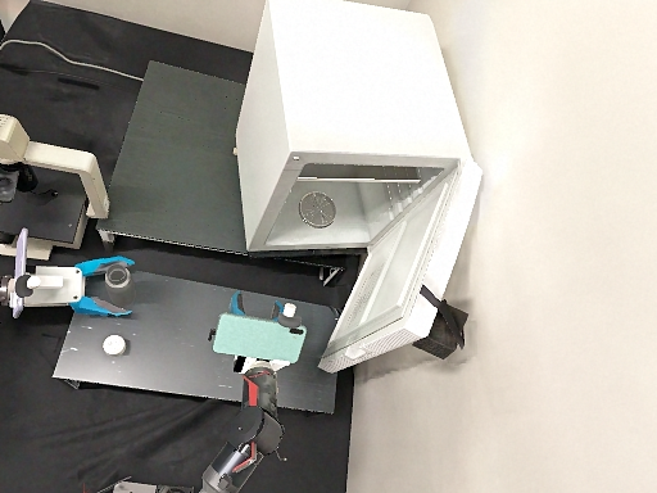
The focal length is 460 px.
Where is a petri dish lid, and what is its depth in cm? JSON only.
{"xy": [316, 216], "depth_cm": 111.7}
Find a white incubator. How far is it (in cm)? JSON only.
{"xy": [334, 72], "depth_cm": 79.7}
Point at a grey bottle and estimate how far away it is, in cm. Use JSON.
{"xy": [118, 283], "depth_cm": 88.4}
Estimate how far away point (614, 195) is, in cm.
55.0
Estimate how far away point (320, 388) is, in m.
1.074
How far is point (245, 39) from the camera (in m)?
1.542
